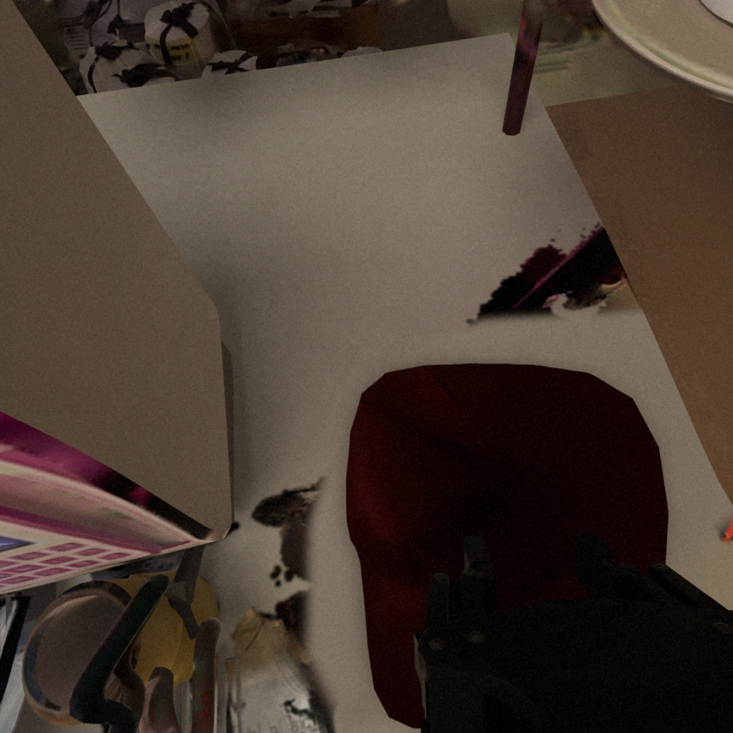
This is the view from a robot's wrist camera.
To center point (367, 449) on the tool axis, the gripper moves 70 millimeters to the left and 19 millimeters up.
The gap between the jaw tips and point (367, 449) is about 124 millimeters.
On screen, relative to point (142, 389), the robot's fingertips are lower.
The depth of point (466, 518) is 248 millimeters.
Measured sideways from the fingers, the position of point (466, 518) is 16 millimeters to the left.
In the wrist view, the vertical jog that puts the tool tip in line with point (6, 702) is 81 millimeters down.
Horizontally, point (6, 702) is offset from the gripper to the left.
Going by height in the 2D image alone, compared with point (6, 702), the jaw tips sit higher.
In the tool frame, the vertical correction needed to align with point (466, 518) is 11 millimeters down.
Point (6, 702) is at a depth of 214 millimeters.
